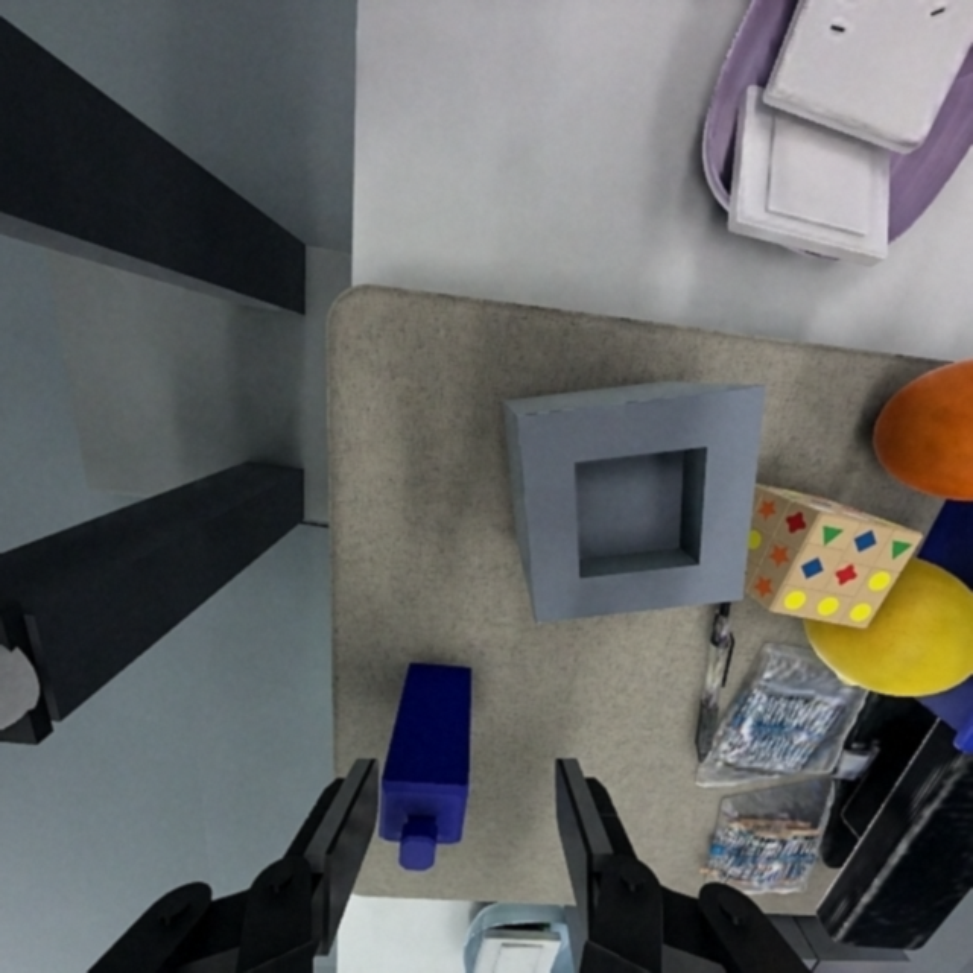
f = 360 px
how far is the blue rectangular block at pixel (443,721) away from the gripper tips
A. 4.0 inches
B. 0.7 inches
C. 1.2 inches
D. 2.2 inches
A.
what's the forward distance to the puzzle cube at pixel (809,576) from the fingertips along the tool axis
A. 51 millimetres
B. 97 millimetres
A.
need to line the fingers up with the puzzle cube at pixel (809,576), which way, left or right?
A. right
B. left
A.
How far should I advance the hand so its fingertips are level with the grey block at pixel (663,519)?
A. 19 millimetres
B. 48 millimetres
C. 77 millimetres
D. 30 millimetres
D.
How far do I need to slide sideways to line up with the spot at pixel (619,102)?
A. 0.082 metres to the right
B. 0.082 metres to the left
A.
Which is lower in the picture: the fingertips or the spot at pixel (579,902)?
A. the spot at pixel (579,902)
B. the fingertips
A.
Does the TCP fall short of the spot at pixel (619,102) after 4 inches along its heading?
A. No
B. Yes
A.
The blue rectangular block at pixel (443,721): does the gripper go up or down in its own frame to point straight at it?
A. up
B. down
B.
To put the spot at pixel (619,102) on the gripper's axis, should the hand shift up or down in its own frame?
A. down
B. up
B.
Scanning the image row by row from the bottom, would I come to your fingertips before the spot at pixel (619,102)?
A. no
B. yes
B.
